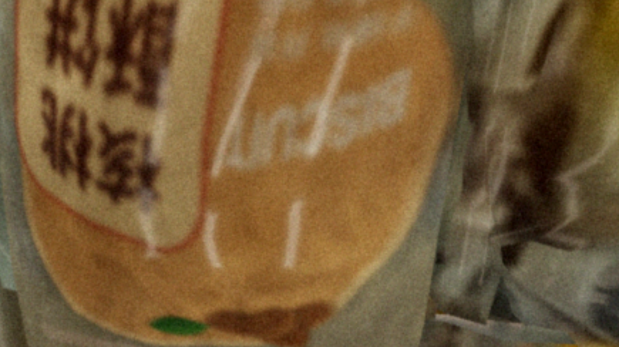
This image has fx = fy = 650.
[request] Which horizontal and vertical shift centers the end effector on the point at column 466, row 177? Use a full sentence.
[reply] Before approaching the point at column 466, row 177, the arm must first move 5.0 cm to the right and 4.0 cm up.
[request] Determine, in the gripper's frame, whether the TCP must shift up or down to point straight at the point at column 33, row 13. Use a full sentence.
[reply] To aim directly at the point at column 33, row 13, the end effector must shift, in its own frame, up.
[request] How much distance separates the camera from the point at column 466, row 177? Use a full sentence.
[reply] The camera sees the point at column 466, row 177 at a depth of 15.2 cm.
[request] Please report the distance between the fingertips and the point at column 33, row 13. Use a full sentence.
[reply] The separation between the fingertips and the point at column 33, row 13 measures 9.3 cm.
